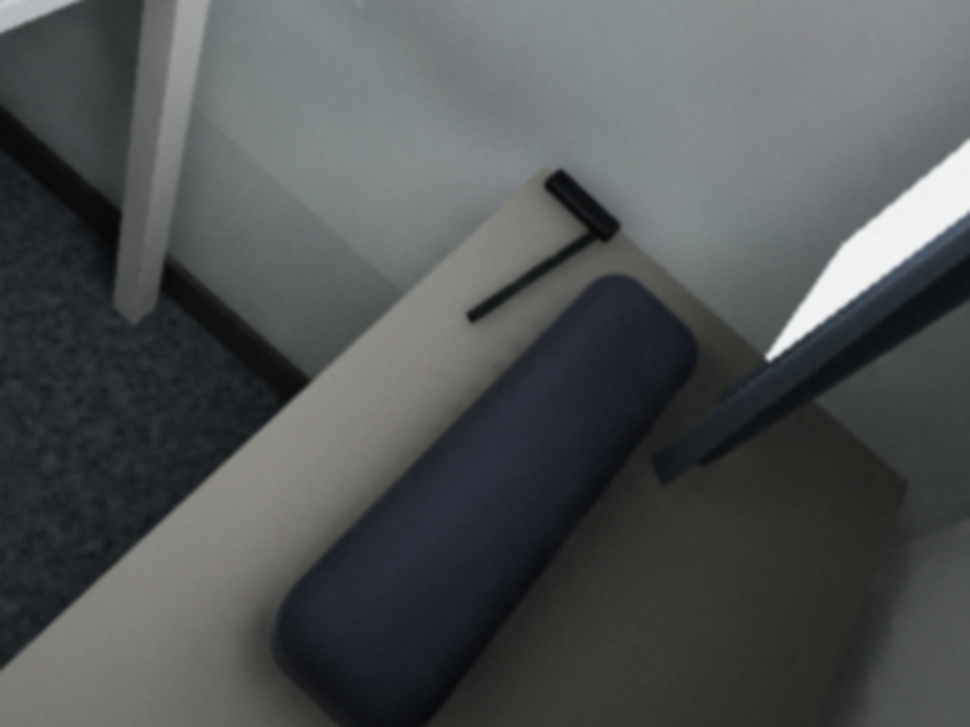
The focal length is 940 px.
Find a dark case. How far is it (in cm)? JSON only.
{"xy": [442, 556], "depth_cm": 52.3}
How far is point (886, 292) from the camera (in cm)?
48.3
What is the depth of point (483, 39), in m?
0.790
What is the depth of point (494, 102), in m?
0.826
